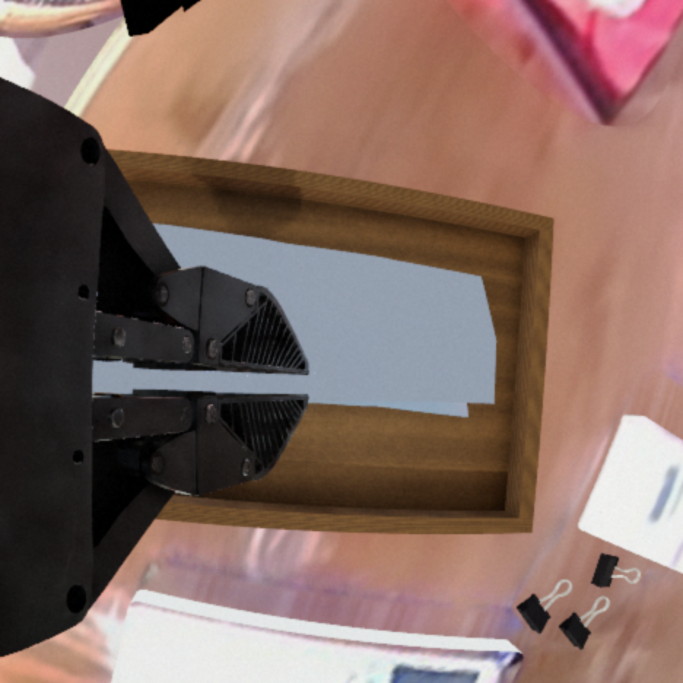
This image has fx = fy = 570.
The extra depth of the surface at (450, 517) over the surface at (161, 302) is 0.130 metres.
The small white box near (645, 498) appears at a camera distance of 0.276 metres.
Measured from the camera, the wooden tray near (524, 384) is 0.268 metres away.
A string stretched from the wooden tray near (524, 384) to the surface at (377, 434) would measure 0.076 metres.
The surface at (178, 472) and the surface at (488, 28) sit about 0.301 metres from each other.
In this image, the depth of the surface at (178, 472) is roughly 0.128 metres.
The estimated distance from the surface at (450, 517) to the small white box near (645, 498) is 0.120 metres.
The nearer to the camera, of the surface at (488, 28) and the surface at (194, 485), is the surface at (194, 485).
